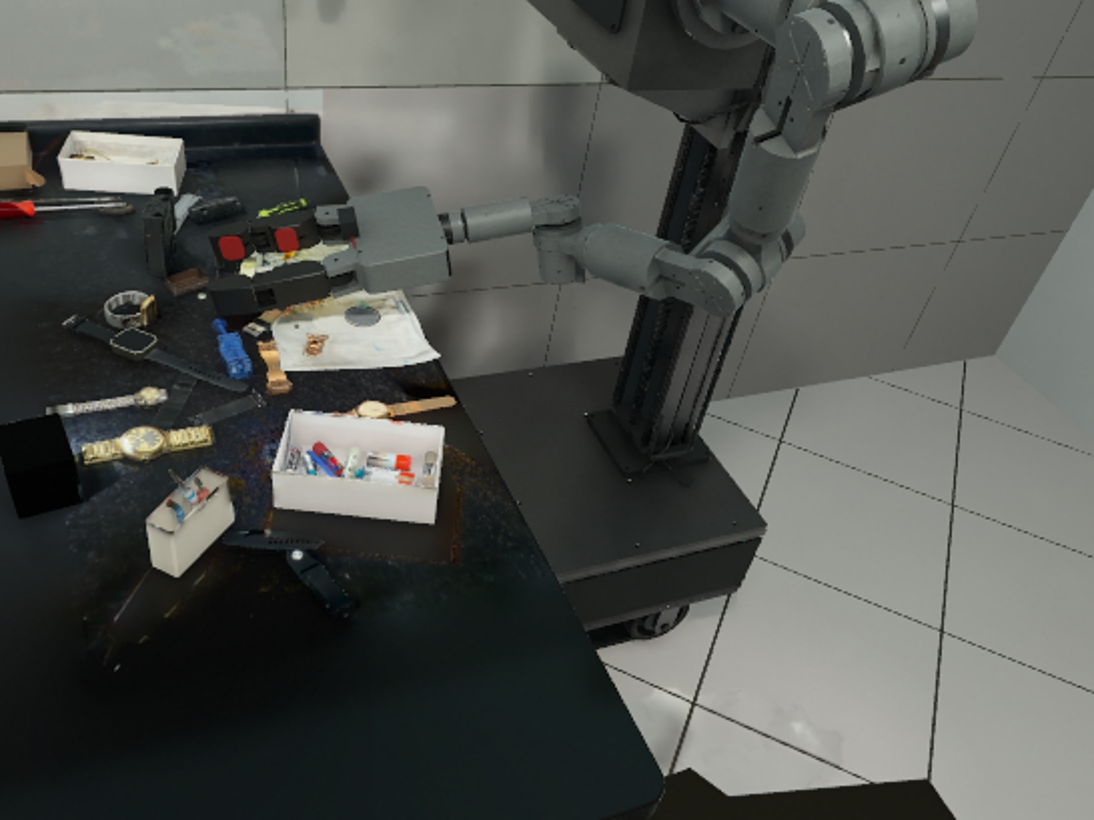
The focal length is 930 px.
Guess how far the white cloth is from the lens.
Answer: 1.21 m
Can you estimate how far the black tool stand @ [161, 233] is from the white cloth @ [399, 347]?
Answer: 0.35 m
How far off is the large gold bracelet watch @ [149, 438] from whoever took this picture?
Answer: 1.01 m
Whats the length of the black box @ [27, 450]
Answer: 0.09 m
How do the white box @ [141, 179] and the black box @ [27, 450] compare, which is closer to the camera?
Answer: the black box
